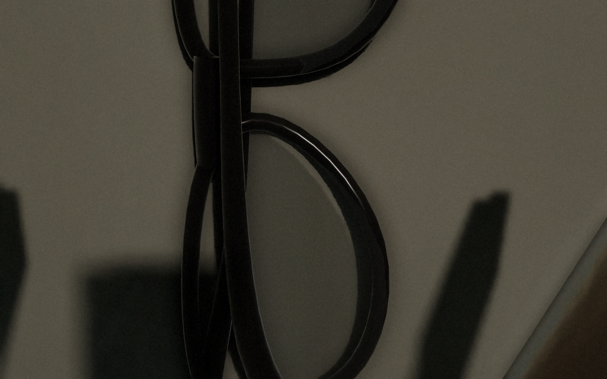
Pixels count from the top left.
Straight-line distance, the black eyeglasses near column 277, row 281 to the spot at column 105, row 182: 4 centimetres.
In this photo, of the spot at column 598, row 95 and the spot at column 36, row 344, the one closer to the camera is the spot at column 598, row 95.
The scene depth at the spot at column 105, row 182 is 14 centimetres.
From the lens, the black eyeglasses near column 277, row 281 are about 15 centimetres away.
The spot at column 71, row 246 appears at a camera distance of 15 centimetres.
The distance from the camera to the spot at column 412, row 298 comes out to 16 centimetres.
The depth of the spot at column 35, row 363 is 16 centimetres.
